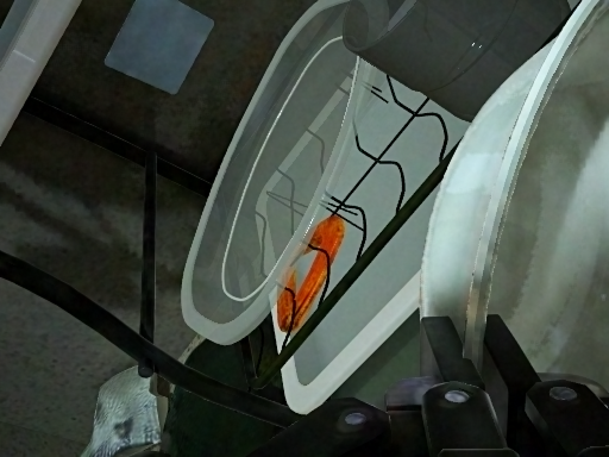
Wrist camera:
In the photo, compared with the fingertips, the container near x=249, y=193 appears higher.
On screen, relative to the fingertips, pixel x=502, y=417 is lower.
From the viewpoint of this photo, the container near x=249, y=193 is 502 mm away.
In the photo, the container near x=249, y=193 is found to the left of the gripper.
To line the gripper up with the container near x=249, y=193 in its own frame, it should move 81 mm to the left and 38 mm down.
